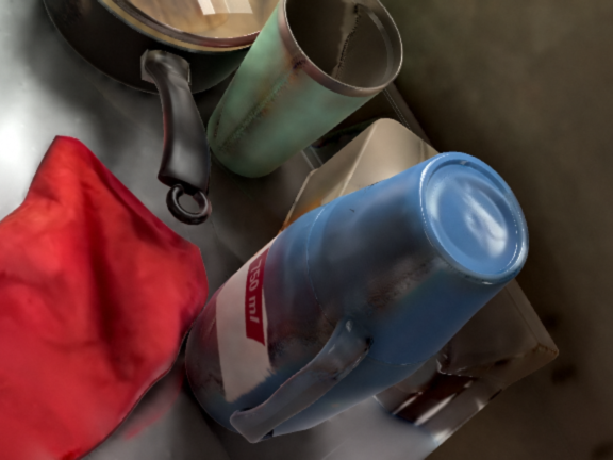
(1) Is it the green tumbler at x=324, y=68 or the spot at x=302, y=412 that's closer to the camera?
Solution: spot at x=302, y=412
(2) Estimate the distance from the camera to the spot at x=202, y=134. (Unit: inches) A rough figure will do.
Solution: 21
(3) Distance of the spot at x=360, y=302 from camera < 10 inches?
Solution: no
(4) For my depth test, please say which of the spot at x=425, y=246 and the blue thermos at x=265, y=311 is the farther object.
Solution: blue thermos at x=265, y=311
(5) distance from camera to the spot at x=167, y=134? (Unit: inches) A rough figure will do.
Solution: 21
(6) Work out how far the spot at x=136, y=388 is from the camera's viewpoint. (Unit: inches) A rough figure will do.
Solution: 21
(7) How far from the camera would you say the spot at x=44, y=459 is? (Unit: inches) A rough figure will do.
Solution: 20
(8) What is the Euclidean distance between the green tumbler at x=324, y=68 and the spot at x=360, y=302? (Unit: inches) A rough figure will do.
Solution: 10
